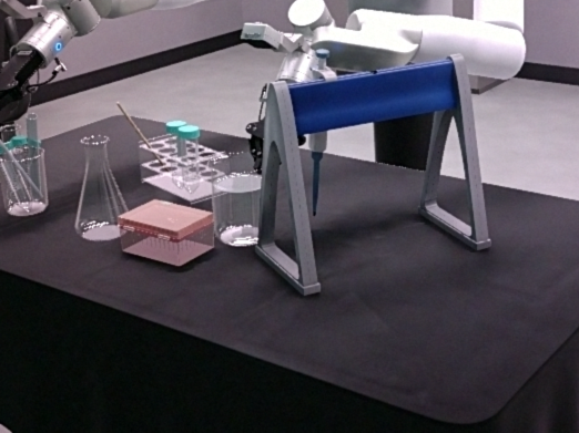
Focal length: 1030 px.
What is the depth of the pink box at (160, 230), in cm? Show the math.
True size ≈ 14.1 cm
Edge pixels: (117, 220), (213, 243)
Apparent size = sqrt((213 - 117)^2 + (243 - 220)^2) = 99 px
Depth = focal length * true size / apparent size = 1030 * 14.1 / 99 = 146.7 cm
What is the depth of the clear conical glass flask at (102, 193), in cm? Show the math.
True size ≈ 15.2 cm
Edge pixels: (100, 240), (106, 137)
Apparent size = sqrt((106 - 100)^2 + (240 - 137)^2) = 103 px
Depth = focal length * true size / apparent size = 1030 * 15.2 / 103 = 152.0 cm
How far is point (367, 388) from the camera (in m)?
1.121
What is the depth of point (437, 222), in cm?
154.0
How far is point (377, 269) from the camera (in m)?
1.410
